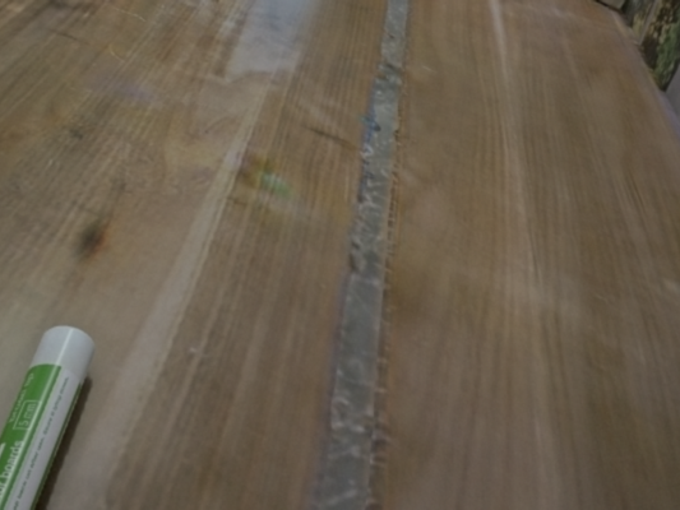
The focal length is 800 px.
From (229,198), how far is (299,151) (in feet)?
0.238

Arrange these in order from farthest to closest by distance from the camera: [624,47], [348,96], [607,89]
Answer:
[624,47], [607,89], [348,96]

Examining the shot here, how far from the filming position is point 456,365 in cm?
35.4

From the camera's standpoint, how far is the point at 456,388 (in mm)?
342

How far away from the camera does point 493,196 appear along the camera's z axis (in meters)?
0.486

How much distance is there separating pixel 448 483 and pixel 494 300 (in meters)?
0.126

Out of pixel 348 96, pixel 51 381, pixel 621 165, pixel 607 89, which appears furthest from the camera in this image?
pixel 607 89

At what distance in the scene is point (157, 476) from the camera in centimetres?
25.7

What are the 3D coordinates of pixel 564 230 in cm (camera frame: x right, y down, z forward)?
(13.6, -1.5, 48.7)

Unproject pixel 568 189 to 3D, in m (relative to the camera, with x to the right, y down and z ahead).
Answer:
(0.151, -0.044, 0.533)

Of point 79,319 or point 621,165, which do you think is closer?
point 79,319

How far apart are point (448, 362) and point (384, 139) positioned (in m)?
0.184

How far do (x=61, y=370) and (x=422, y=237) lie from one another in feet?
0.727

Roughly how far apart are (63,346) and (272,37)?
1.124 feet

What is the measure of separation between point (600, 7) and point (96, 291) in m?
0.807

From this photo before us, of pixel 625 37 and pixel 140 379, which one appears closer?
pixel 140 379

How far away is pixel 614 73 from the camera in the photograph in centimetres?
76.3

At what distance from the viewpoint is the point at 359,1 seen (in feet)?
2.174

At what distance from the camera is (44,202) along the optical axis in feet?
1.102

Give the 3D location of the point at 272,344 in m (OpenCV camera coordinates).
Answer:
(-0.027, 0.036, 0.321)

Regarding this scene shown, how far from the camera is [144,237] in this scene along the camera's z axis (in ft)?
1.123

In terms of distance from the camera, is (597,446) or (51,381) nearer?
(51,381)

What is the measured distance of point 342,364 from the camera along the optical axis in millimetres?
328
